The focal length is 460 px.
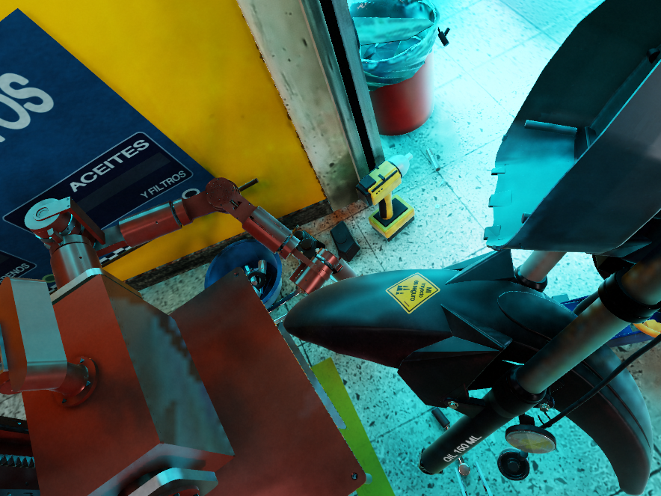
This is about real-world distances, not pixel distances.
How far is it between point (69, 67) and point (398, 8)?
975 mm

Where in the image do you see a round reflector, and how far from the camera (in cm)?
[530,433], 54.5 cm

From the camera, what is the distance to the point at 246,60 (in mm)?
945

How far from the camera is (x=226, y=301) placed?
3.598 feet

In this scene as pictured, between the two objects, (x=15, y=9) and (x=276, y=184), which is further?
(x=276, y=184)

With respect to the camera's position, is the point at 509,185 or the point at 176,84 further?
the point at 176,84

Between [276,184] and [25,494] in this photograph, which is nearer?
[25,494]

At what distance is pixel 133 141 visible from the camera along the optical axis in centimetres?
102.1

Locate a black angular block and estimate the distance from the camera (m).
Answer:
(341, 241), 1.355 m

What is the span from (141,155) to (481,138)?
1018 mm

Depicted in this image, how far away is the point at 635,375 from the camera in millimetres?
1051

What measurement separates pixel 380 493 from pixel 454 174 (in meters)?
0.908

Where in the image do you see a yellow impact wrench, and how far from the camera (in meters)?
[394, 211], 1.330 meters

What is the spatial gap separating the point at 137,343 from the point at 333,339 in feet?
1.004

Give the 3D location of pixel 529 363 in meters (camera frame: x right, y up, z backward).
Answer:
(0.215, -0.125, -0.502)

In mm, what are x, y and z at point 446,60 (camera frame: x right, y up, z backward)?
(421, 683, -1654)

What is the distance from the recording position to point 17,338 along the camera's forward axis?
0.504m

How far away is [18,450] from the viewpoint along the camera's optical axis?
75.3cm

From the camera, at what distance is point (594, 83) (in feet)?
1.495

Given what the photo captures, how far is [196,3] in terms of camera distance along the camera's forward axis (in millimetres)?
822
